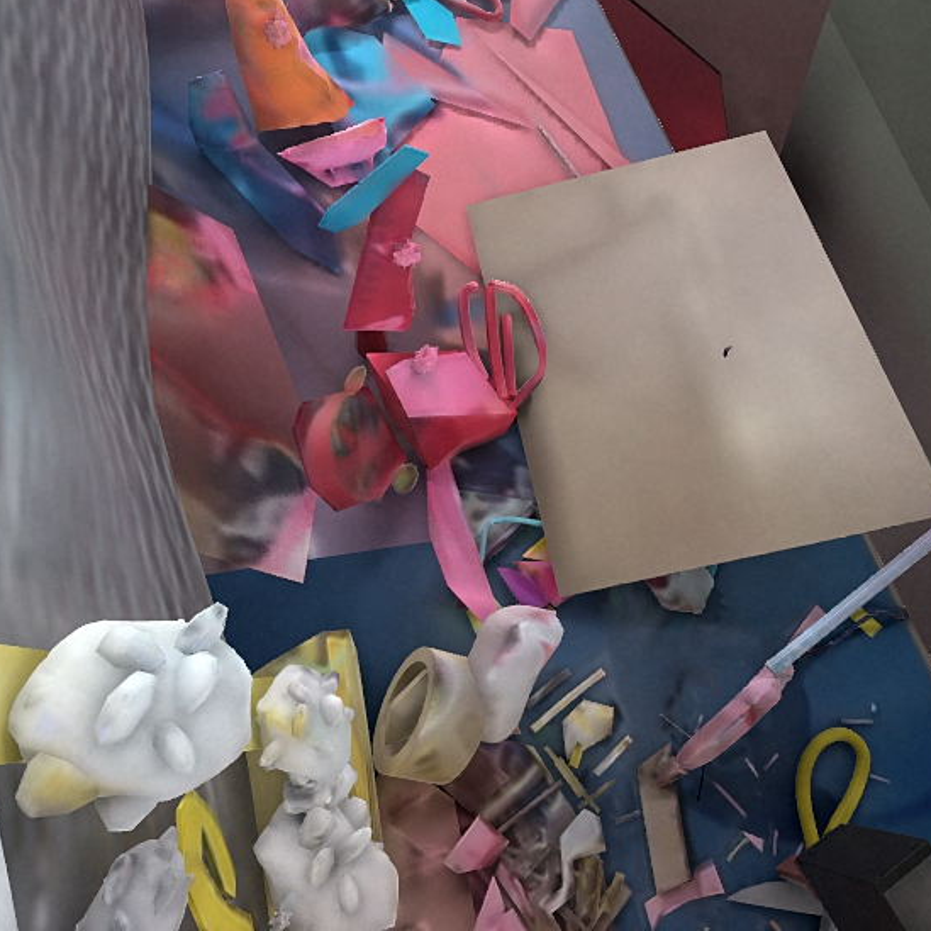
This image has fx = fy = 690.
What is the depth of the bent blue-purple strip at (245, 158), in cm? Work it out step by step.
Actual span ≈ 21.6 cm
Opposite edges: (189, 80), (324, 266)
Apparent span = √((324 - 189)² + (266 - 80)²) = 230 px
Depth = focal length · actual span / apparent span = 690 · 21.6 / 230 = 64.8 cm
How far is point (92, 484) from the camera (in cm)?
43.3
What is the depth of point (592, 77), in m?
0.84
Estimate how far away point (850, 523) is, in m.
0.55
